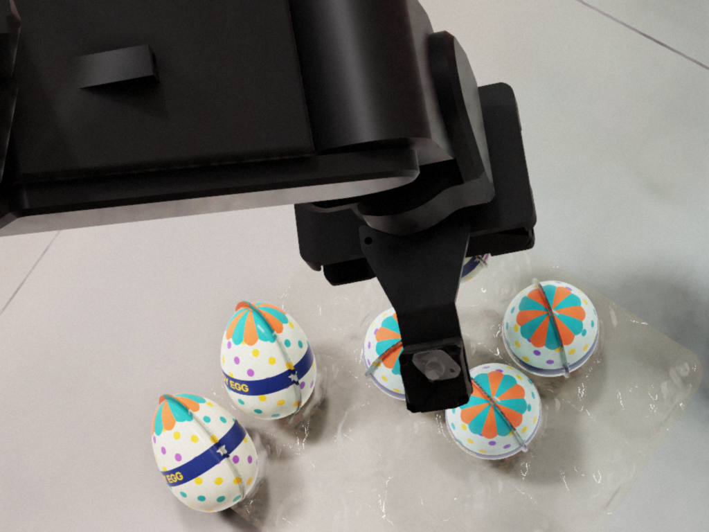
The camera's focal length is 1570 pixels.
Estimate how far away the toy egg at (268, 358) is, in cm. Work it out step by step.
Real span ≈ 6.2 cm
Edge pixels: (268, 303), (268, 419)
Apparent span = 419 - 303 = 116 px
Distance from the camera = focal length · real span / apparent span = 1570 · 6.2 / 116 = 83.9 cm
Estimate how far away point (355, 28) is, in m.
0.517
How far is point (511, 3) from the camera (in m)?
0.895
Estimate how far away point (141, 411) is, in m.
0.873
